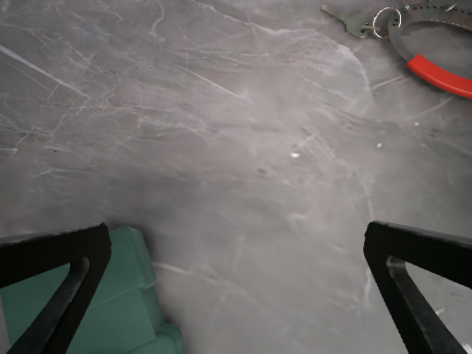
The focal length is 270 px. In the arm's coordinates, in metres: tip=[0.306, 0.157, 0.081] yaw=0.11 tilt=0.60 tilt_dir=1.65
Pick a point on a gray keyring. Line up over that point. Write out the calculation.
Gray keyring: pixel (418, 65)
Spot straight below the gripper: (234, 248)
Error right in the image: about 0.153 m
Error up in the image: about 0.147 m
Image right, in the arm's axes = (cos(yaw), sin(yaw)) = (cos(0.11), sin(0.11)) = (0.994, 0.110)
Image up, in the arm's axes = (-sin(yaw), cos(yaw)) = (-0.110, 0.994)
Move = error right * image right + error up * image up = 0.153 * (0.994, 0.110) + 0.147 * (-0.110, 0.994) = (0.136, 0.163) m
Target = tip + move = (0.306, 0.157) + (0.136, 0.163) = (0.442, 0.320) m
Length of the move = sqrt(0.136^2 + 0.163^2) = 0.212 m
Lined up before the move (within 0.02 m)? 0.212 >= 0.02, so no
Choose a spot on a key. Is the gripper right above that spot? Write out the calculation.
Key: pixel (355, 24)
Spot straight below the gripper: (234, 248)
Error right in the image: about 0.112 m
Error up in the image: about 0.200 m
Image right, in the arm's axes = (cos(yaw), sin(yaw)) = (cos(0.11), sin(0.11)) = (0.994, 0.110)
Image up, in the arm's axes = (-sin(yaw), cos(yaw)) = (-0.110, 0.994)
Move = error right * image right + error up * image up = 0.112 * (0.994, 0.110) + 0.200 * (-0.110, 0.994) = (0.089, 0.211) m
Target = tip + move = (0.306, 0.157) + (0.089, 0.211) = (0.395, 0.368) m
Length of the move = sqrt(0.089^2 + 0.211^2) = 0.229 m
Lined up (within 0.02 m)? 0.229 >= 0.02, so no
